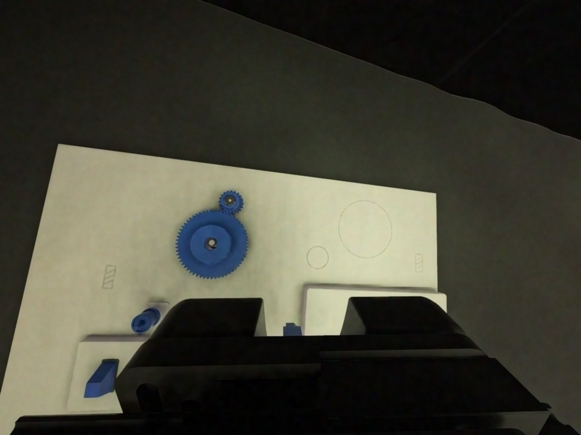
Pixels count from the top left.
The image puts the blue stepped cylinder at 143,321 at a depth of 157 mm.
The depth of point 414,152 is 255 mm.
The z-distance from the camera to the small blue gear at 223,198 is 183 mm.
Point 298,312 appears at a camera distance of 203 mm.
The blue stepped cylinder at 143,321 lies at a distance from the small blue gear at 223,198 of about 112 mm.
The distance between the lens and point 425,158 is 256 mm.
